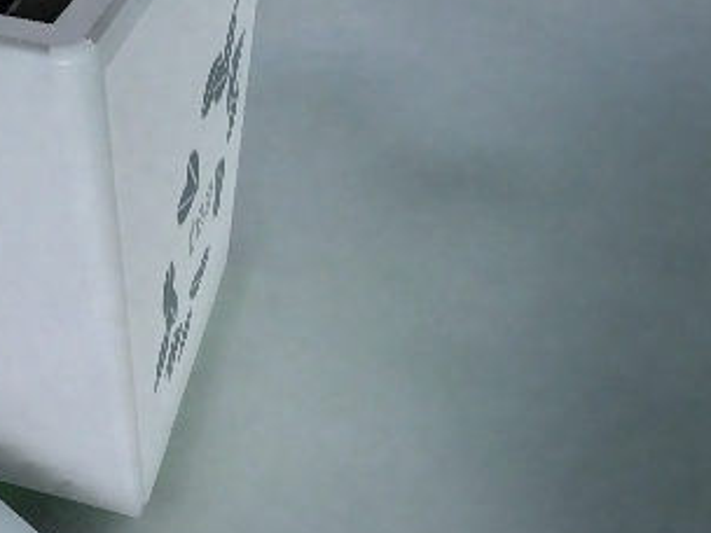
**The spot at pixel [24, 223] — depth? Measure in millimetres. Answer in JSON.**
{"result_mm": 44}

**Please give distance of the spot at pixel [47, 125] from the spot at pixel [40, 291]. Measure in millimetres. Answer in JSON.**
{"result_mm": 19}

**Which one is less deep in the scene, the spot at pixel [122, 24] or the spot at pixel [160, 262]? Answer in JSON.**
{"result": "spot at pixel [122, 24]"}

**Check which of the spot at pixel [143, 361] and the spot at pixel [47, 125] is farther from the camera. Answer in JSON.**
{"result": "spot at pixel [143, 361]"}

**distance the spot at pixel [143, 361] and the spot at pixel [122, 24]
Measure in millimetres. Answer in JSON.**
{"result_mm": 40}

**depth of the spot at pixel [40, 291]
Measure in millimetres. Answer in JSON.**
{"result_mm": 49}

